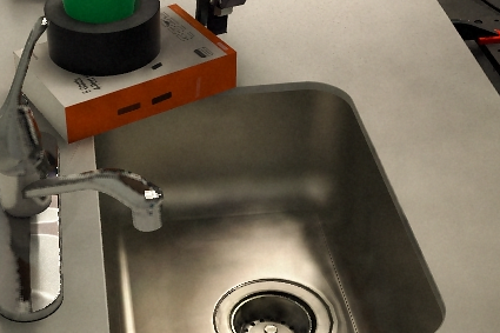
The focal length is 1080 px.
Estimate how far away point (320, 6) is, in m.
1.275
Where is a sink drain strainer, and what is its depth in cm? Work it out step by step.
Position in the image: (275, 317)
Edge pixels: (230, 323), (311, 323)
Apparent span = 311 - 230 = 81 px
Actual span ≈ 7.9 cm
Depth = focal length · actual span / apparent span = 1080 · 7.9 / 81 = 105.3 cm
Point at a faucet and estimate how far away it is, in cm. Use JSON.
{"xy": [20, 190], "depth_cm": 91.7}
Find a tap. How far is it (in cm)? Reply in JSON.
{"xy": [19, 237], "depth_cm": 91.3}
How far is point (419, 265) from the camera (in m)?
0.932
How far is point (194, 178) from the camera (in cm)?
120.4
